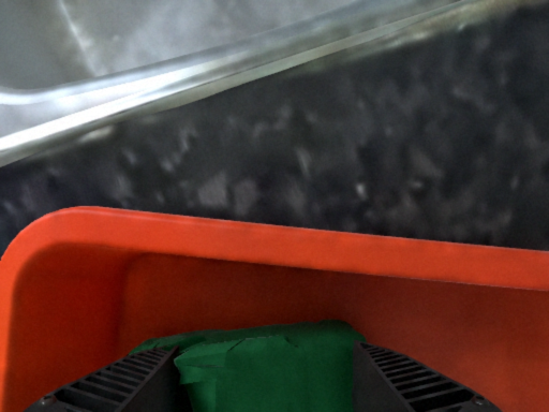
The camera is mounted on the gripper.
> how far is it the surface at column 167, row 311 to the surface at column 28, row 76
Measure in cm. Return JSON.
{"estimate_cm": 22.3}
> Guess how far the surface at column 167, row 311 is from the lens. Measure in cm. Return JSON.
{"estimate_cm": 16.3}
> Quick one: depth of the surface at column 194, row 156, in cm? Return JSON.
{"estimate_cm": 16.8}
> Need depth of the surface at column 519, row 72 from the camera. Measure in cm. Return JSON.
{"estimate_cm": 16.9}
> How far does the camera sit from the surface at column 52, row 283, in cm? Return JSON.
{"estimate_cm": 11.9}
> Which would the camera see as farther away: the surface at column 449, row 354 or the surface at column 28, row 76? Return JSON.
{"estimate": "surface at column 28, row 76"}
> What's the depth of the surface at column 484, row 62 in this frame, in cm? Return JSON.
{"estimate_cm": 16.9}
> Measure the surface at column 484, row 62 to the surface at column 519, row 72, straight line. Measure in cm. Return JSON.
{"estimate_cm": 1.8}
